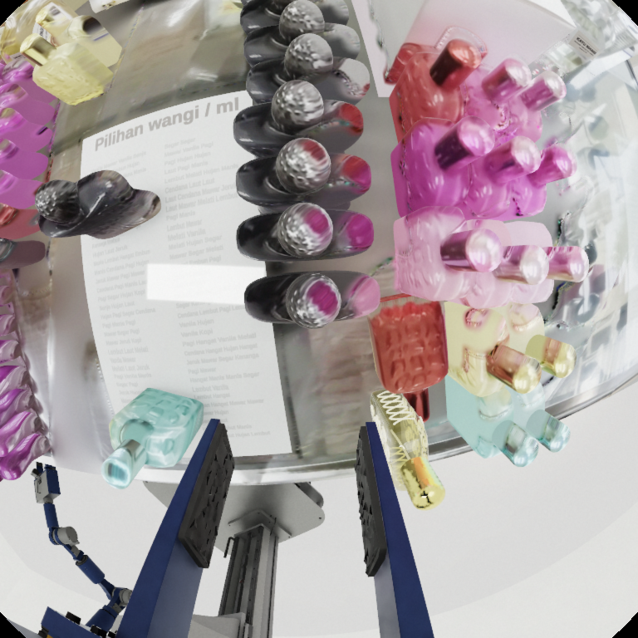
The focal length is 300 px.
depth reading for the yellow bottles at (490, 360) - 0.163 m.
depth reading for point (493, 319) - 0.170 m.
straight-line distance point (324, 85) to the magenta bottles at (427, 149) - 0.070 m.
measured depth of the gold cylinder at (414, 477) - 0.159 m.
the magenta bottles at (427, 149) camera range - 0.149 m.
camera depth of the red bottle at (426, 82) - 0.139 m.
measured depth of the pink bottles at (443, 257) - 0.152 m.
distance camera to point (282, 309) - 0.147 m.
